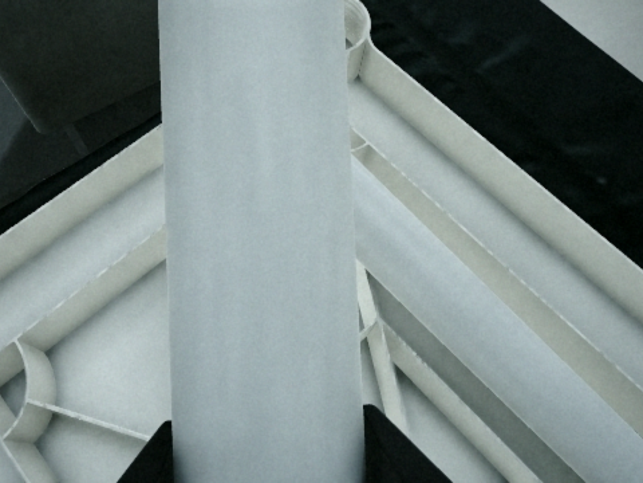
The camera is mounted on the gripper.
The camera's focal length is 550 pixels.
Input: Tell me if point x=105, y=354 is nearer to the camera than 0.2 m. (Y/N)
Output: N.
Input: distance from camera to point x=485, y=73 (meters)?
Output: About 0.421 m.
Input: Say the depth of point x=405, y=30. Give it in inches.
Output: About 17.0 in.
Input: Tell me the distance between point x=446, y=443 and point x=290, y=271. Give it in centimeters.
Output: About 26.8 cm.
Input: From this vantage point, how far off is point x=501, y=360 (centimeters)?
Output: About 26.4 cm.
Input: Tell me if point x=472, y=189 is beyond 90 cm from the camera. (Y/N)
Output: N.
